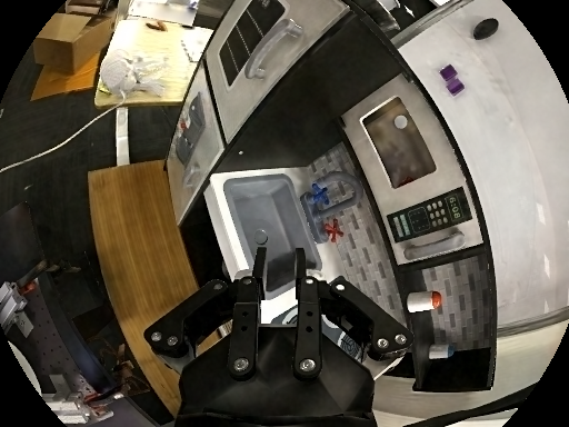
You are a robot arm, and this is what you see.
Q: Which is closer to where the photo was taken from, the faucet at x=349, y=178 or the microwave door at x=396, y=162?
A: microwave door
Q: Tell me the distance from the camera to the light grey toy door at x=272, y=38. I need it in centimetres. Digits only.
A: 17.5
Q: How far from the camera would you say the spot at x=283, y=72 is? I need it in centimetres. Digits only.
A: 21.5
Q: How far back from the lens is the white shaker at x=432, y=301? I need it in centimetres. Digits only.
A: 25.9
Q: Work out how far the spot at x=339, y=368 is from the camera's viewpoint. I need it in centimetres. Digits only.
A: 6.8
